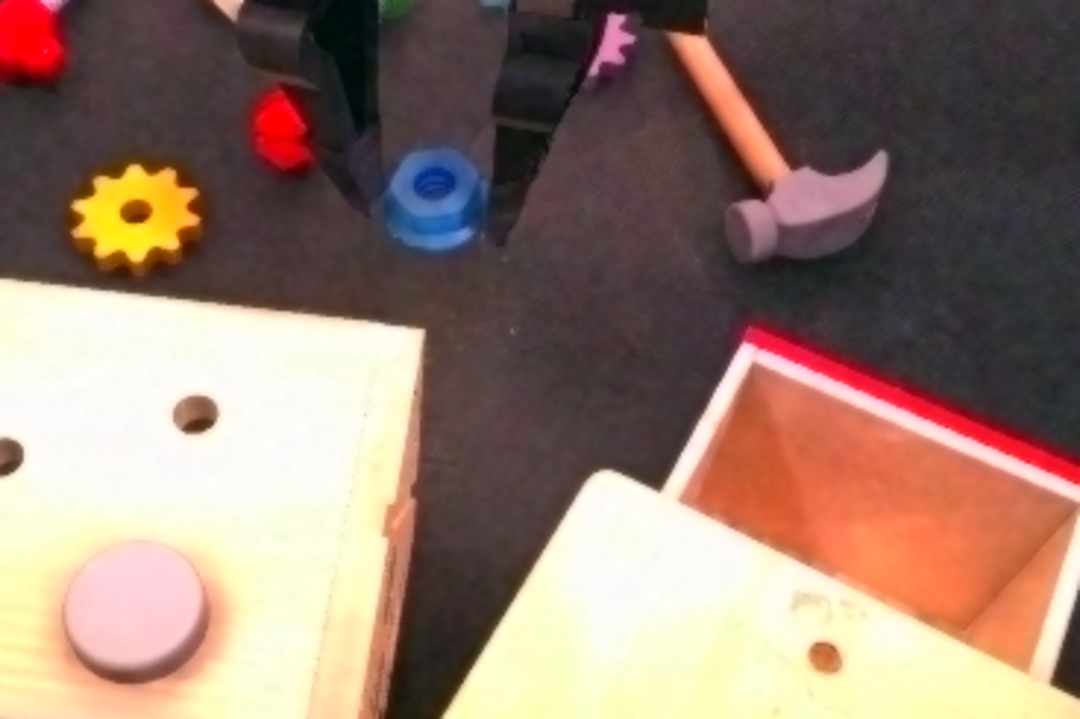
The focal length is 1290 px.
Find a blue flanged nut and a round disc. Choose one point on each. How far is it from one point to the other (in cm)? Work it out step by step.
Blue flanged nut: at (412, 174), depth ≈ 40.1 cm
Round disc: at (104, 617), depth ≈ 30.3 cm
Offset in the image plane ≈ 14.0 cm
Depth offset = 40.1 − 30.3 = 9.8 cm
Total distance = √(offset in the image plane² + depth offset²) = √(14.0² + 9.8²) = 17.1 cm
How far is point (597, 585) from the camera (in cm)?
34.0
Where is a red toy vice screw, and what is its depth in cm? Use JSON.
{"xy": [4, 54], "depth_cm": 57.3}
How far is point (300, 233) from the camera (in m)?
0.55
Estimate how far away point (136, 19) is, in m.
0.62
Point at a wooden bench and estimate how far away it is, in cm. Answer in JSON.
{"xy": [297, 535], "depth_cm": 32.7}
